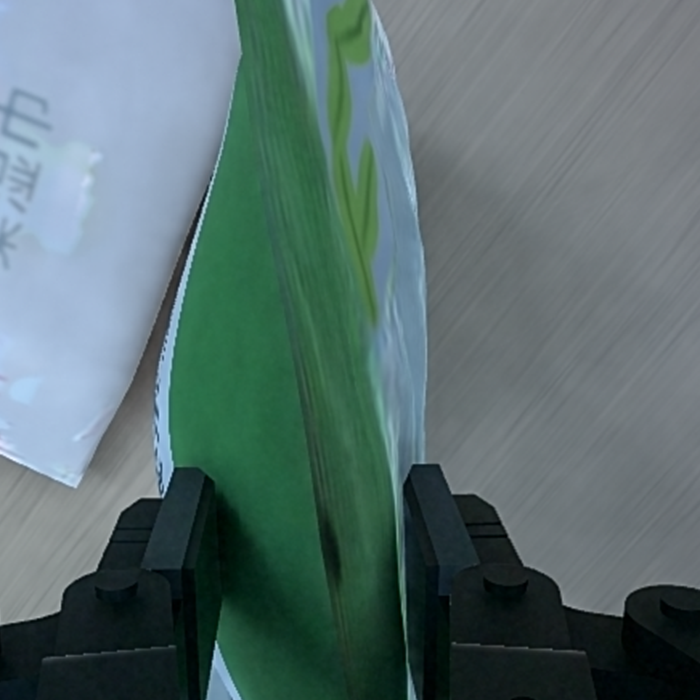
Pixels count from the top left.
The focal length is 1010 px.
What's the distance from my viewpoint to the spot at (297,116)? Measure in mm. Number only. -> 127
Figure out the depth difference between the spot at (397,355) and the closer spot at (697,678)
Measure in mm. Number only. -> 43
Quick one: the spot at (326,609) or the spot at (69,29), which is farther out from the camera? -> spot at (69,29)
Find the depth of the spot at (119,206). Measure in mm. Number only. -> 260
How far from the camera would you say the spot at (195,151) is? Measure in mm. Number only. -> 262
